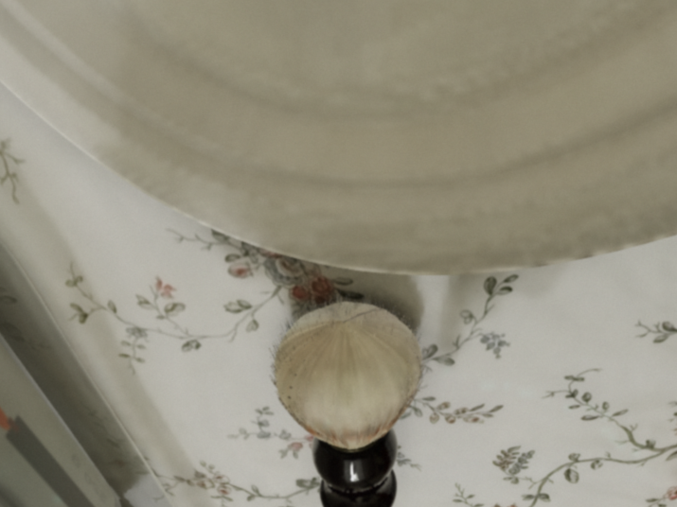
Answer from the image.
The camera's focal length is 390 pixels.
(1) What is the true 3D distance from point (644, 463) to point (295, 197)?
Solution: 8.0 inches
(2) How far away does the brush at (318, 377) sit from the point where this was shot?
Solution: 4.7 inches
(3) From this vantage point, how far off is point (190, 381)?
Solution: 7.5 inches
